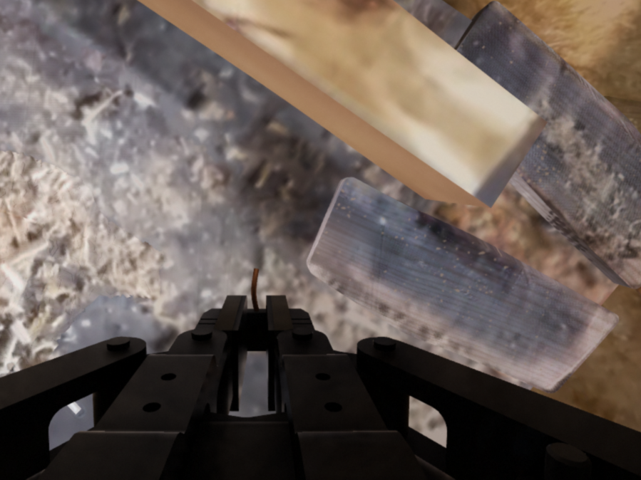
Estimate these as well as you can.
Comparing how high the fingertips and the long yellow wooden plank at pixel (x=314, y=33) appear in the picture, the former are lower.
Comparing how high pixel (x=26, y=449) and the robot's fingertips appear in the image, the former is lower.
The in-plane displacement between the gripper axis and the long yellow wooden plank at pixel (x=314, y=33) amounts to 2.2 cm to the right and 10.6 cm up.
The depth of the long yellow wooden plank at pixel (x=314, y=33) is 15.3 cm.
